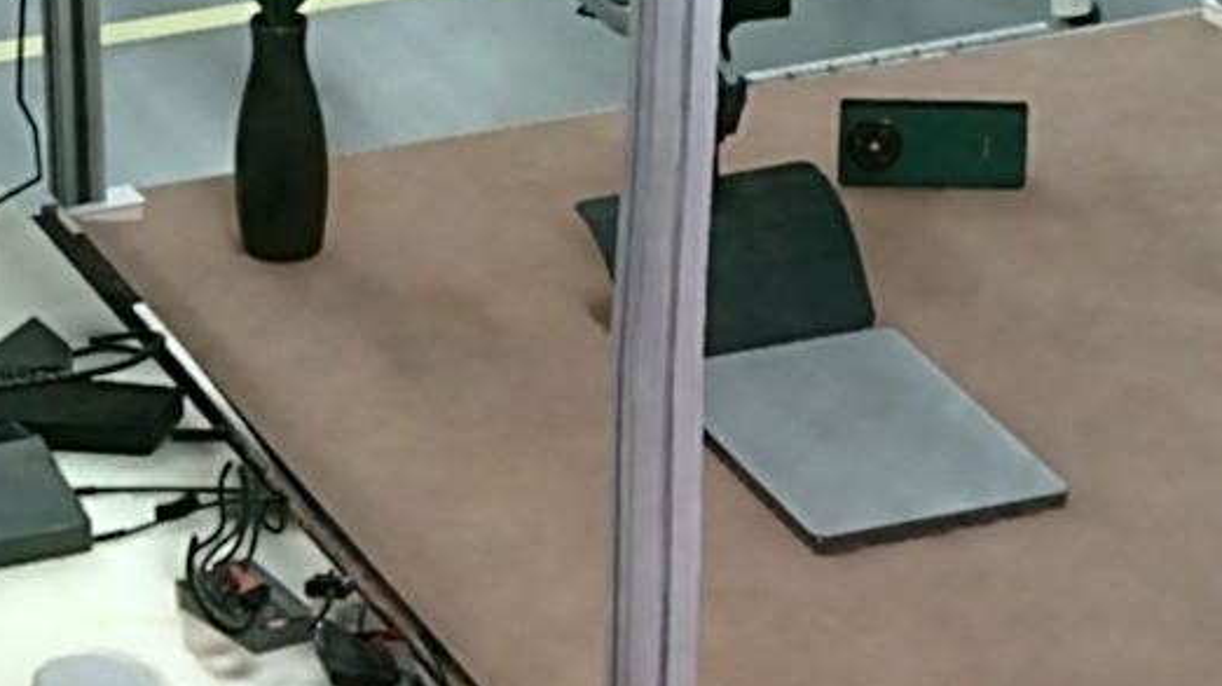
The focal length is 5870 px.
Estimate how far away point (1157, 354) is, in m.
4.616
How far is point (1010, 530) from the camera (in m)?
4.352
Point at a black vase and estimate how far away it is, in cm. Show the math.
Position in the image: (279, 232)
Edge pixels: (282, 28), (282, 263)
Apparent span = 263 - 28 = 235 px
Real span ~ 19.9 cm
Distance from the camera = focal length * real span / apparent span = 5870 * 19.9 / 235 = 497.1 cm
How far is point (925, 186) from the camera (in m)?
4.885
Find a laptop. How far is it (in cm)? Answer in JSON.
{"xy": [888, 443], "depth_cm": 444.0}
